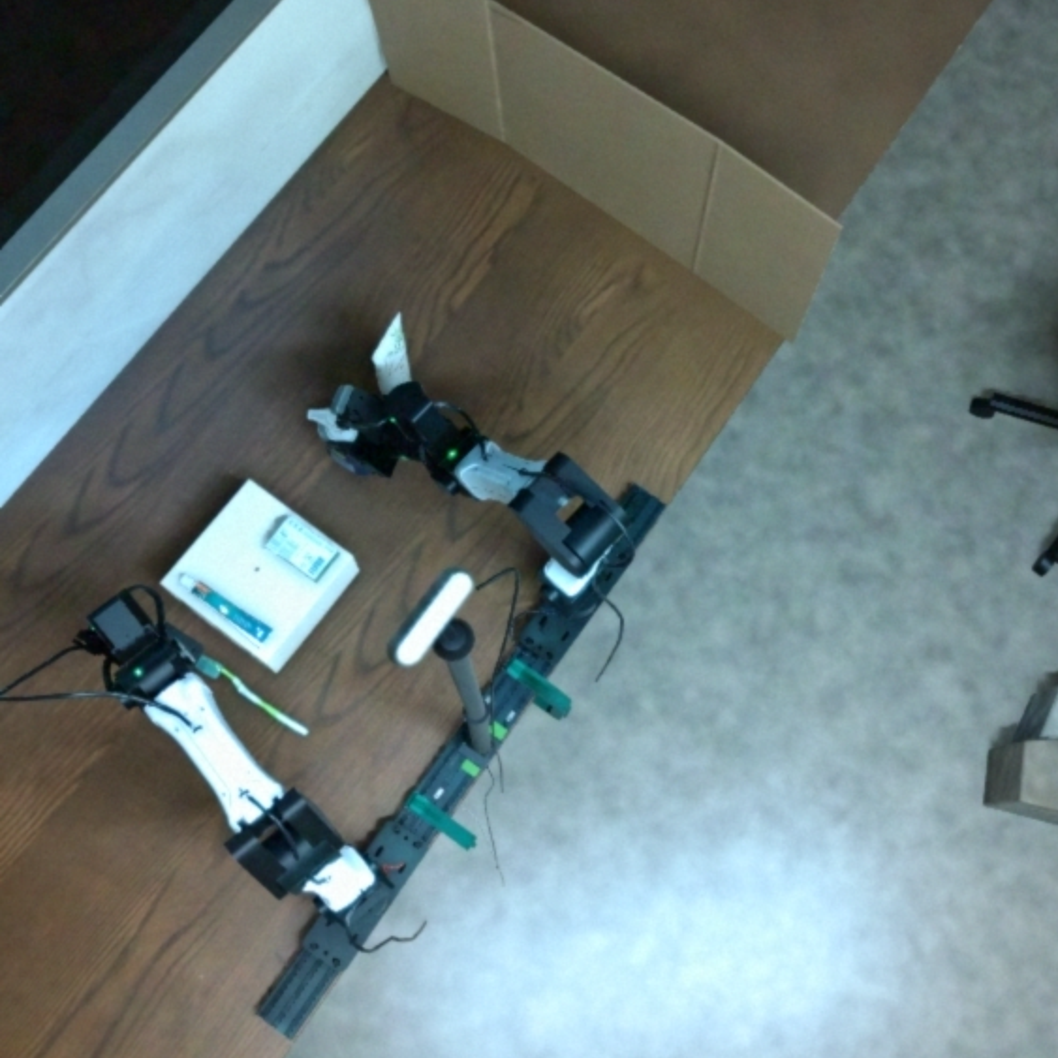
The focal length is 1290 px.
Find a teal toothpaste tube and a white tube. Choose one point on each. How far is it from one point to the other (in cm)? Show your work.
Teal toothpaste tube: at (254, 628), depth ≈ 176.9 cm
White tube: at (389, 373), depth ≈ 185.6 cm
Gap in the image plane ≈ 39.7 cm
Depth gap = 185.6 − 176.9 = 8.7 cm
Distance = √(gap in the image plane² + depth gap²) = √(39.7² + 8.7²) = 40.6 cm
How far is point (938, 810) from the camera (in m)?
2.618
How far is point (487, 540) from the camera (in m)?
1.939
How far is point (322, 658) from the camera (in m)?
1.870
